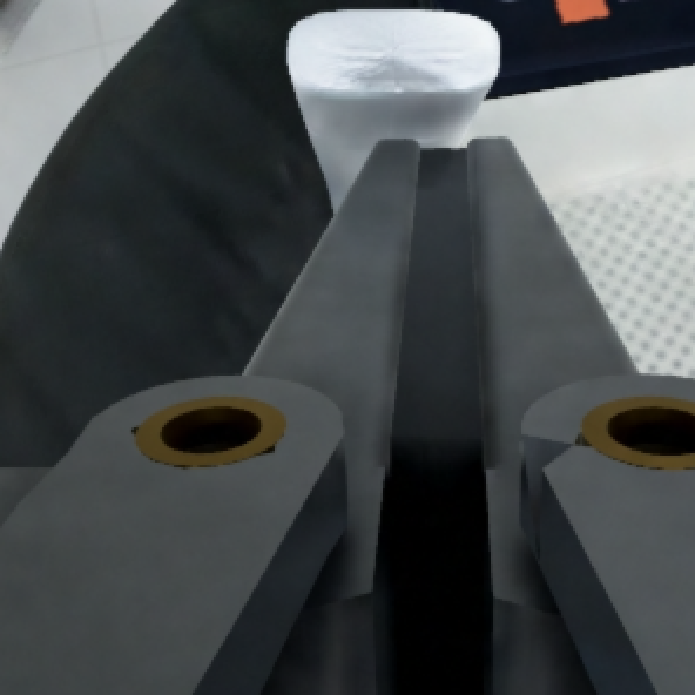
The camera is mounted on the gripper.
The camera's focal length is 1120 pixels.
deeper of the surface at (480, 365) and the surface at (632, 17)	the surface at (632, 17)
the surface at (613, 151) distance from lens	242 mm
more remote of the surface at (81, 538) and the surface at (447, 240)	the surface at (447, 240)
sensor-to-surface at (583, 348) distance	62 mm
the surface at (597, 428) depth	43 mm
d(the surface at (81, 538), the surface at (632, 17))	269 mm
direct distance the surface at (597, 428)–the surface at (480, 365)	20 mm
